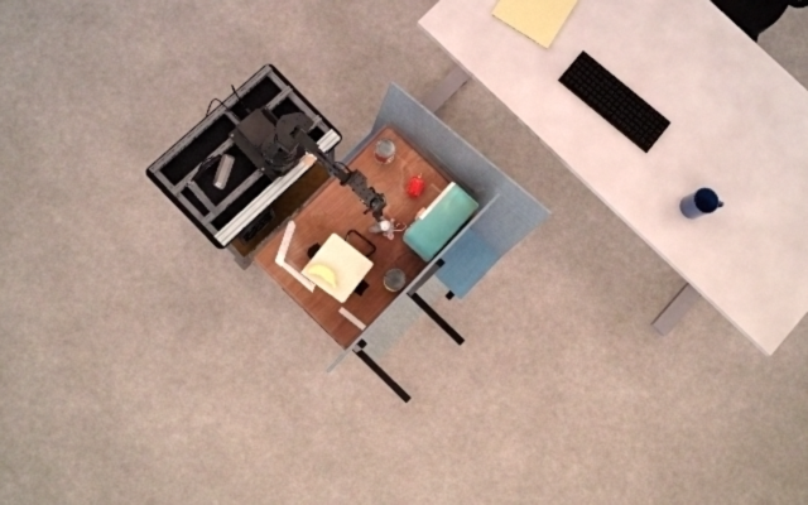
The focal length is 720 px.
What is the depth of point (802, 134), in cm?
230.2
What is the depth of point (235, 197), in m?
2.174
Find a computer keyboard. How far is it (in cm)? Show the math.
Pixel: (640, 114)
Opposite edges: (570, 65), (658, 138)
Span in the image = sqrt((658 - 570)**2 + (138 - 65)**2) = 114 px
Actual span ~ 35.7 cm
Depth = focal length * actual span / span in the image = 720 * 35.7 / 114 = 225.5 cm
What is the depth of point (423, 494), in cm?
273.5
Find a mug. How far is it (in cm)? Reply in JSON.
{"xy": [700, 203], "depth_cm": 223.0}
